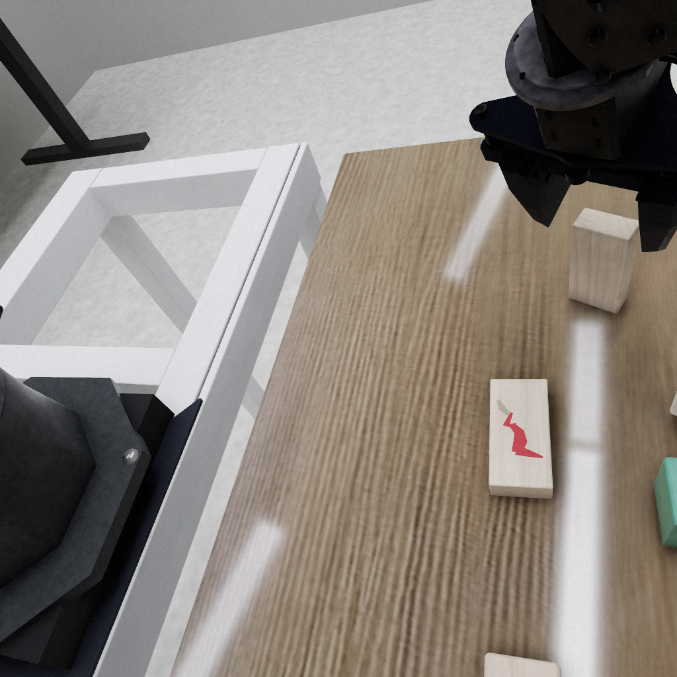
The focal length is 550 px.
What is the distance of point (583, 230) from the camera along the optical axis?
0.889ft

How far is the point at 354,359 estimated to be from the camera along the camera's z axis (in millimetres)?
335

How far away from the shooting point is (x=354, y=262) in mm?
386

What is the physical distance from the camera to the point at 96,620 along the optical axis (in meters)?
0.271

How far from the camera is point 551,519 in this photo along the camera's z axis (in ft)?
0.819

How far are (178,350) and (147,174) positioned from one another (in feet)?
0.783

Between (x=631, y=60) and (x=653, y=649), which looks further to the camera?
(x=653, y=649)

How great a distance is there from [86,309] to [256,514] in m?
1.588

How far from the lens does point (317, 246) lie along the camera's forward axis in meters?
0.407

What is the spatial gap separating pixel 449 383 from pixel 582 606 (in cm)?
12.3

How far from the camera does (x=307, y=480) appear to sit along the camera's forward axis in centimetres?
29.6

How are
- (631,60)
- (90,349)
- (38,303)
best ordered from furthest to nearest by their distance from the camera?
(38,303), (90,349), (631,60)

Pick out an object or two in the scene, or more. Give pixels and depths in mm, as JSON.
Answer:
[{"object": "natural rectangle block", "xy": [595, 251], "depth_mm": 276}]

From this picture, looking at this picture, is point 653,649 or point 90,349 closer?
point 653,649

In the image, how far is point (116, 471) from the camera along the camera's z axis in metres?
0.289

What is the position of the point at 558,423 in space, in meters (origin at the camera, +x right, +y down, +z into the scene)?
(0.110, 0.043, 0.275)

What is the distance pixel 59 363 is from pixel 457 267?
0.954ft

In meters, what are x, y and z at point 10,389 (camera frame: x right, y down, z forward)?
(-0.156, 0.024, 0.261)
